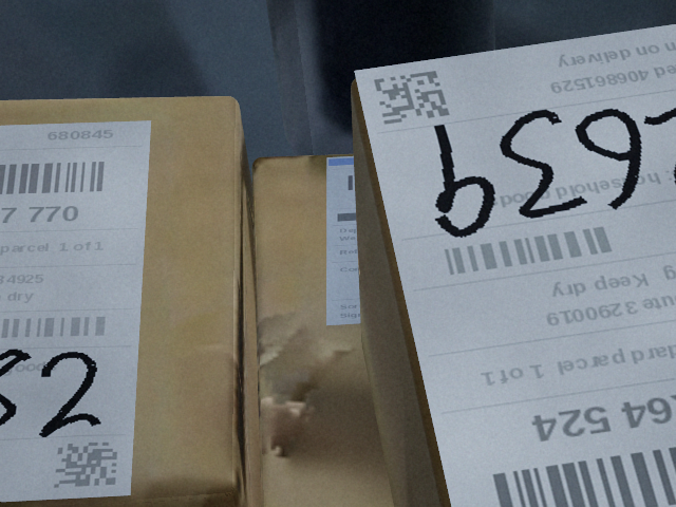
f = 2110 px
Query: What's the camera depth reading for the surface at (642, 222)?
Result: about 0.386 m
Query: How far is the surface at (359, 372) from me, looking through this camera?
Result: about 0.478 m
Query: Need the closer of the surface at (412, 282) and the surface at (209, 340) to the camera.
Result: the surface at (412, 282)
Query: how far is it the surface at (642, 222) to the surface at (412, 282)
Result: about 0.044 m
